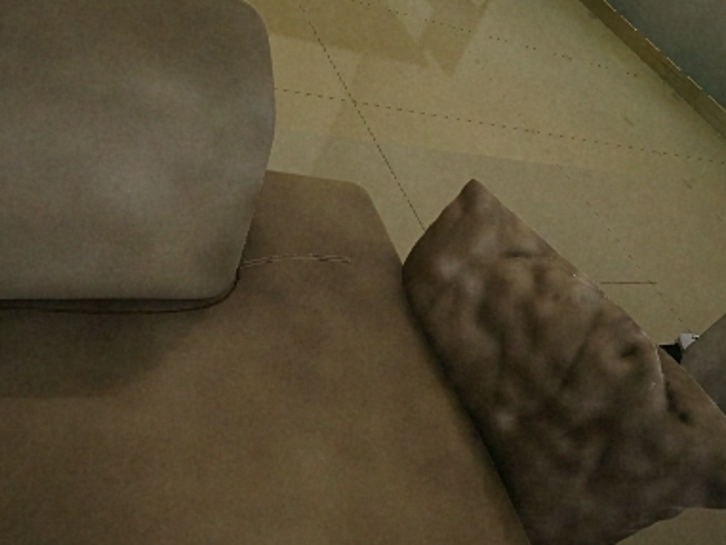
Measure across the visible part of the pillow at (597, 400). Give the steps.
True span: about 30.0 cm
Edge pixels: (495, 194), (657, 522)
Apparent span = sqrt((657 - 495)^2 + (522 - 194)^2) = 366 px
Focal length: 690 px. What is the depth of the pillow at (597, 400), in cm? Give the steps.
Depth = focal length * true span / apparent span = 690 * 30.0 / 366 = 56.6 cm
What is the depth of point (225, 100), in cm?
46.6
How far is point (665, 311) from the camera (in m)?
1.604
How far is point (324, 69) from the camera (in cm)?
174.6
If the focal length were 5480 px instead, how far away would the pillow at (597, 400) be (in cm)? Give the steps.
Depth = focal length * true span / apparent span = 5480 * 30.0 / 366 = 449.2 cm
